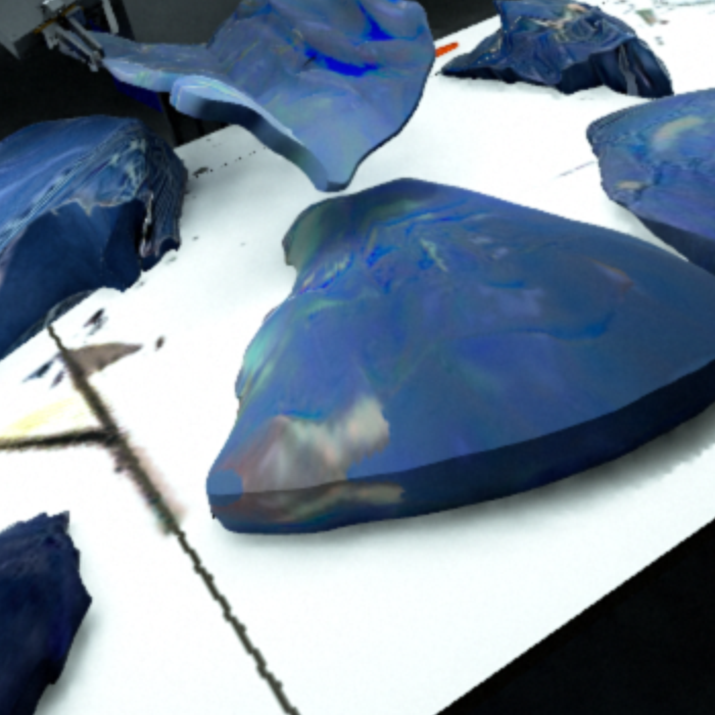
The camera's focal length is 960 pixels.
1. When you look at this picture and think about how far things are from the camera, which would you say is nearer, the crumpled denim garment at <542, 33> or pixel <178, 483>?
Pixel <178, 483>.
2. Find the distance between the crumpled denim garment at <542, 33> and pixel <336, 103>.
1.7 ft.
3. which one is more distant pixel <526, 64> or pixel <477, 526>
Pixel <526, 64>.
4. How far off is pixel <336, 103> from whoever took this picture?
4.6 ft.
